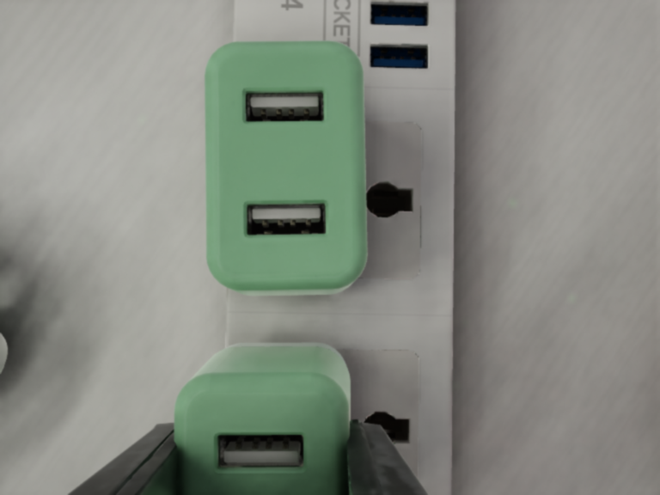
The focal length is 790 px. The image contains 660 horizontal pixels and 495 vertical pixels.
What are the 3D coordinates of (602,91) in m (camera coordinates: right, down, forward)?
(0.072, -0.041, 0.206)

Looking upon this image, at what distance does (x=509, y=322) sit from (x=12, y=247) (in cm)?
12.8

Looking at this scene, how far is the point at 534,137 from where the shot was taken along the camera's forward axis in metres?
0.205

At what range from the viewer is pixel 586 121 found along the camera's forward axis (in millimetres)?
206

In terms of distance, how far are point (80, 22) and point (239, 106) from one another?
99 millimetres

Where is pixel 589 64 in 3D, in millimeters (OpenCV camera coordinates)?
(68, -48, 207)

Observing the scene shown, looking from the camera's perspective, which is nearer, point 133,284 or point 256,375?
point 256,375

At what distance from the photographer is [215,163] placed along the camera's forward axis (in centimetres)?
12.4

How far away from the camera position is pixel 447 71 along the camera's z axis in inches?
6.81

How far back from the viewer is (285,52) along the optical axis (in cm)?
12.5

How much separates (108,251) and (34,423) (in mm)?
47

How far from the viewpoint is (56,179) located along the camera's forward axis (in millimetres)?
200

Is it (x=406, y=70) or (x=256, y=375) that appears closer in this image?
(x=256, y=375)

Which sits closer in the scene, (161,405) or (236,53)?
(236,53)

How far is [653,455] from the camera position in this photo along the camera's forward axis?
20.1cm

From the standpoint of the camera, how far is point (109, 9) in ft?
0.667

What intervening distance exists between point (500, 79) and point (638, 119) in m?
0.038
